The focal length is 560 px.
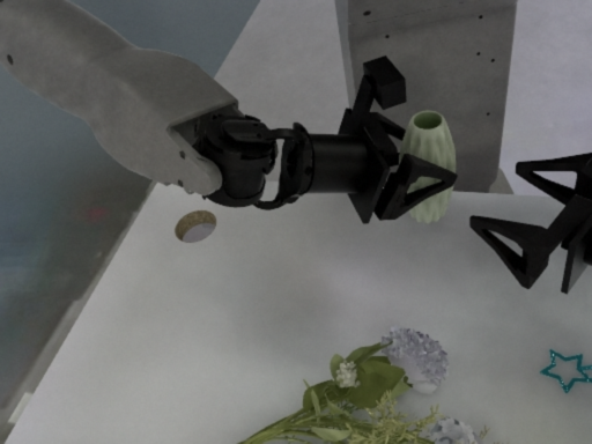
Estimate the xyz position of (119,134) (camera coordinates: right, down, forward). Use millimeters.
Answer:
(-164, -81, 517)

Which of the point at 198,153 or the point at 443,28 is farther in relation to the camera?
the point at 443,28

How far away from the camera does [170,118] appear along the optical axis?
0.474m

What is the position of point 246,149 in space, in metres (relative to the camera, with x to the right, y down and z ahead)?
(-0.041, -0.061, 0.469)

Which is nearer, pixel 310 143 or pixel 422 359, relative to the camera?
pixel 422 359

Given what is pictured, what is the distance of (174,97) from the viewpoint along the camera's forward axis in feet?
1.618

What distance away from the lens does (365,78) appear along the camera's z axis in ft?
1.594

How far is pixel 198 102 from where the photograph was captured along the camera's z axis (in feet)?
1.644

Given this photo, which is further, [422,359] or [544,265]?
[544,265]

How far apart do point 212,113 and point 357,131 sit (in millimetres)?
148

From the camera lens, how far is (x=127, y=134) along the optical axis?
508 millimetres

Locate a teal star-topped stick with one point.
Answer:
[581, 369]

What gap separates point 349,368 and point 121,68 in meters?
0.335

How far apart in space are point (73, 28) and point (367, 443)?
464mm

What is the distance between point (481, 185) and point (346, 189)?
1.106ft

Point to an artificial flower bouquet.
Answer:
(378, 377)

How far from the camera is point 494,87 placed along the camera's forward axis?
0.667 metres

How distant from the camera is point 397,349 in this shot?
1.507 feet

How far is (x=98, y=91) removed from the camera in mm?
512
